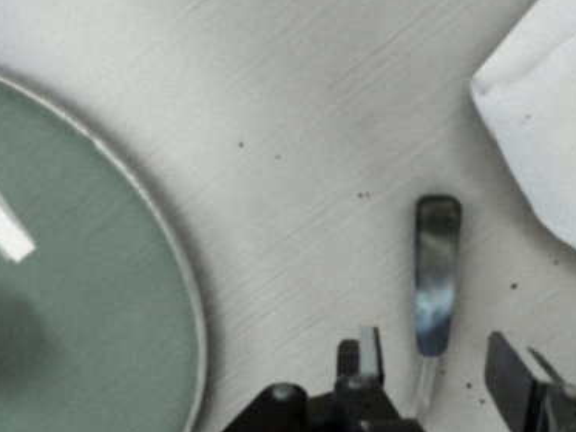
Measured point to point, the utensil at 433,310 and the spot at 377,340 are 6.9cm apart.
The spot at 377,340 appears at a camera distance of 14.5cm.
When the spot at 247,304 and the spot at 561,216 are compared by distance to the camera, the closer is the spot at 561,216.
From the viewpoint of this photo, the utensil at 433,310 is 20.3cm away.
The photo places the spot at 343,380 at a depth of 11.8cm.
